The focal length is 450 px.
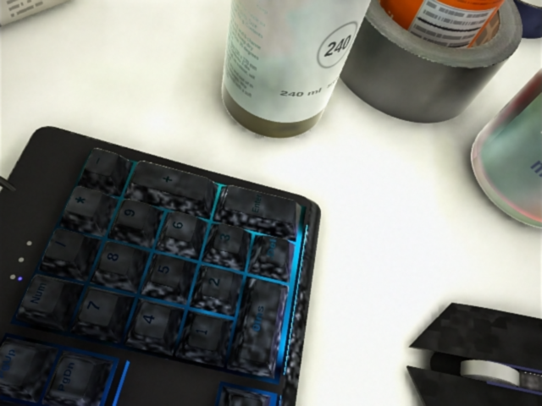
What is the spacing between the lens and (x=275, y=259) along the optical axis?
0.178m

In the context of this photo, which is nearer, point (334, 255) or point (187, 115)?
point (334, 255)

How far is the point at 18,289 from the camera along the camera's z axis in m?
0.164

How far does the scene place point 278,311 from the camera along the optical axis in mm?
170

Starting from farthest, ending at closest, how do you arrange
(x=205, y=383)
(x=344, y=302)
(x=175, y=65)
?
(x=175, y=65), (x=344, y=302), (x=205, y=383)

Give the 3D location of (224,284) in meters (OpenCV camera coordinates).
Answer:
(-0.017, 0.031, 0.169)

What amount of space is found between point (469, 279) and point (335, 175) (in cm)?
8.5

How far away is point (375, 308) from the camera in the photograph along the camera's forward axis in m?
0.208

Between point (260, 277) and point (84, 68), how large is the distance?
0.154 meters

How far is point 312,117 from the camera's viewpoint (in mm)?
235

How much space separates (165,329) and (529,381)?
0.473 feet

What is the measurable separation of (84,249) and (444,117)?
0.692 ft

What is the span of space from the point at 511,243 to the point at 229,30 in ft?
0.595

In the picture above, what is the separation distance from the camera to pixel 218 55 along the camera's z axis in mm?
265

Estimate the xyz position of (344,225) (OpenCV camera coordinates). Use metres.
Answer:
(0.037, 0.011, 0.225)

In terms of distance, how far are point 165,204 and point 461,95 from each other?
174 mm

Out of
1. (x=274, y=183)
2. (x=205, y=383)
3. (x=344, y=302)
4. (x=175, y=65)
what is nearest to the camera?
(x=205, y=383)

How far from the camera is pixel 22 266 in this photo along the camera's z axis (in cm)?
16.8

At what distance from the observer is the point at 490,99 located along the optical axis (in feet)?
0.947

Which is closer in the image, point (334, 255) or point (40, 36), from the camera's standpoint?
point (334, 255)

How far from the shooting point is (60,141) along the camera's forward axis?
195 millimetres

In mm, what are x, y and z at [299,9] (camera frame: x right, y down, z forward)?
(11, -73, 170)

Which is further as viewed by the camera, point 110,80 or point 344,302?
point 110,80
